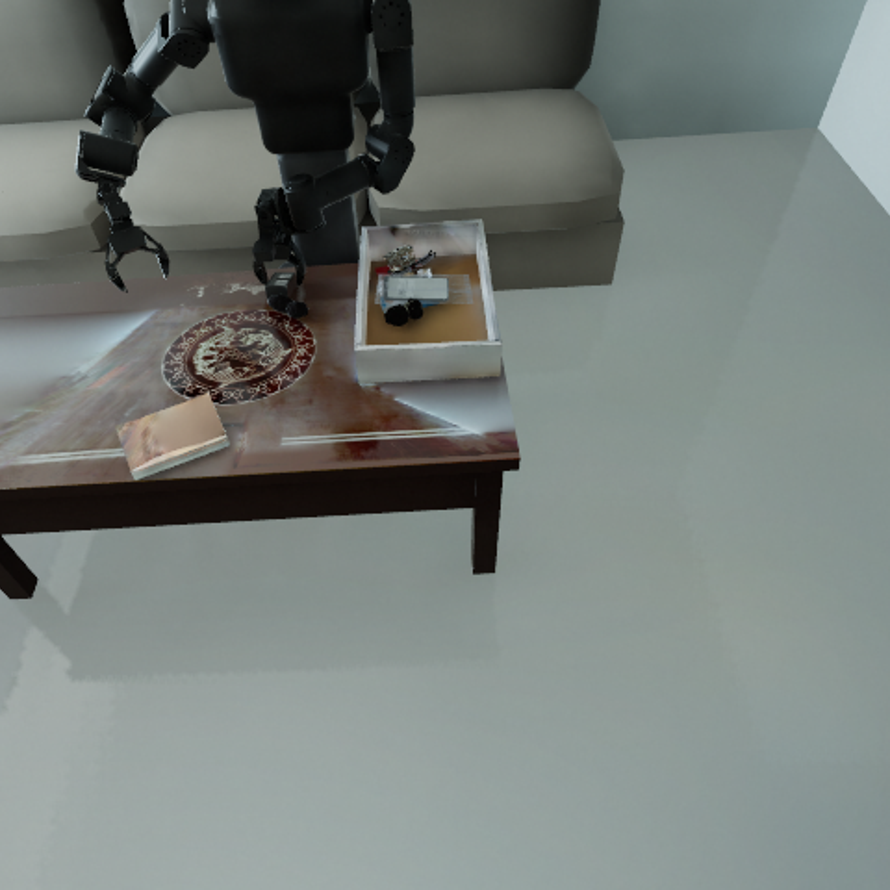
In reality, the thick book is 13 centimeters wide.
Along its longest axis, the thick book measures 21 centimeters.
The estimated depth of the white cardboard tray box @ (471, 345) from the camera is 162 centimeters.
